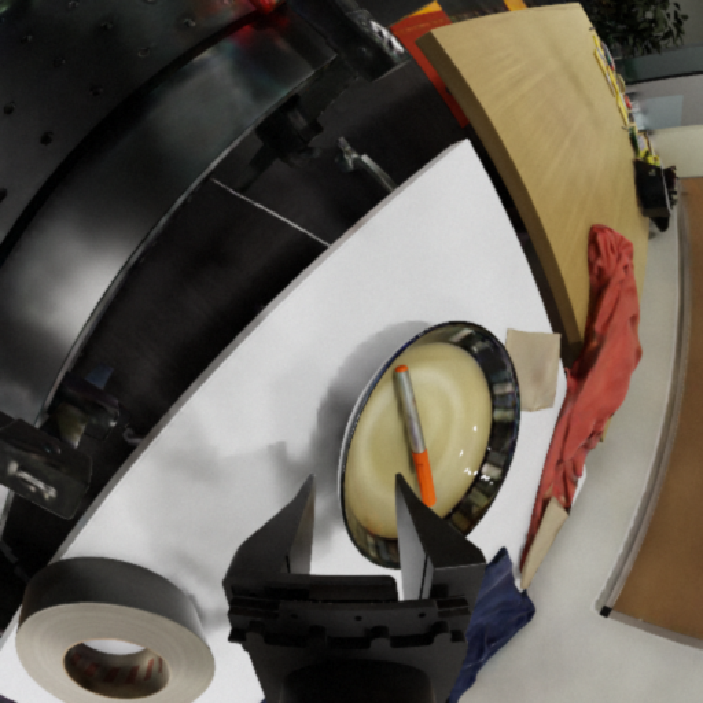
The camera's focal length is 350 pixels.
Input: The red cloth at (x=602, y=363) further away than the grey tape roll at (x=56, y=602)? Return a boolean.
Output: true
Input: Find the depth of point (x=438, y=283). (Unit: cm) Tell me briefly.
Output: 31.1 cm, roughly.
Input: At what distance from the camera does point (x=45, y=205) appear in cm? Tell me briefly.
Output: Roughly 8.7 cm from the viewpoint.
